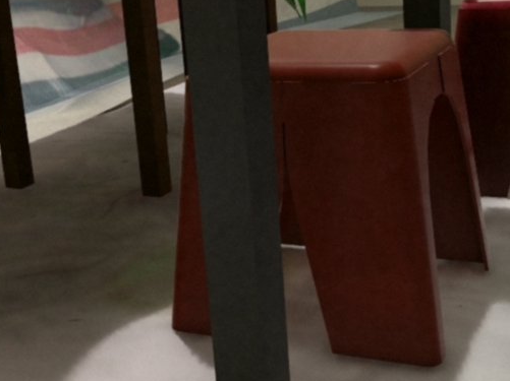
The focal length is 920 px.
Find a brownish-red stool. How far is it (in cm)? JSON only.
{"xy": [361, 184], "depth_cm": 75.7}
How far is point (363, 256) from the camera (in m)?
0.771
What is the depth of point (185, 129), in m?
0.822
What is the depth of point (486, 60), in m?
1.145
